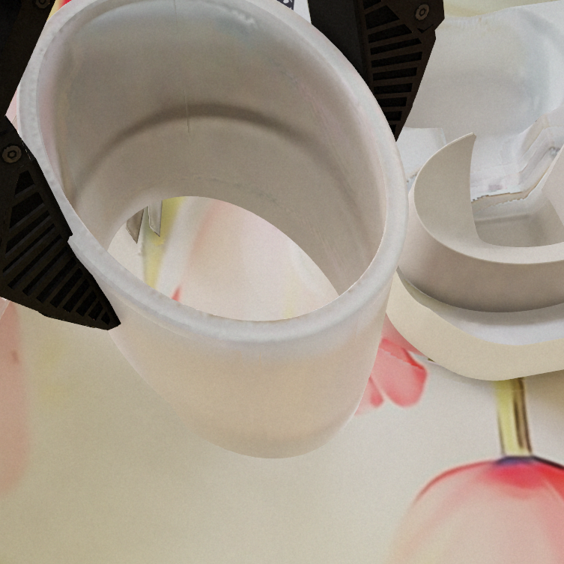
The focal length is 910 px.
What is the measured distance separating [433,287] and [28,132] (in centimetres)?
23.0

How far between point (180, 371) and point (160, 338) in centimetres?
2.4

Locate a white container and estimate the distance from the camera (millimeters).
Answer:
[218,105], 321 millimeters

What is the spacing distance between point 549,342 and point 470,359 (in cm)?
3.9

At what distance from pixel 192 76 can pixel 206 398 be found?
10.9 centimetres

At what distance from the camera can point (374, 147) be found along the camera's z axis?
0.25 meters

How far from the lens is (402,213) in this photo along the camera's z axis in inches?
9.33

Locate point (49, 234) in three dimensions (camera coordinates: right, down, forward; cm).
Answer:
(-5.8, -1.2, 22.9)

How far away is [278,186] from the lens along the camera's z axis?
346mm

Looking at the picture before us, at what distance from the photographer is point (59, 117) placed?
0.930 feet

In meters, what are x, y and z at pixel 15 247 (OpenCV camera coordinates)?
(-0.066, -0.009, 0.226)

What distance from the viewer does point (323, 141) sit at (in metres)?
0.29

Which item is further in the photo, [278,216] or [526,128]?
[526,128]

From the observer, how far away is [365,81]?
0.844ft

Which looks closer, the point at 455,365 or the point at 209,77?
the point at 209,77

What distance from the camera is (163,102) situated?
322 millimetres

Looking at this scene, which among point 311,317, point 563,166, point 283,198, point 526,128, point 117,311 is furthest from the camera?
point 526,128

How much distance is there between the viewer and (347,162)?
0.937 feet
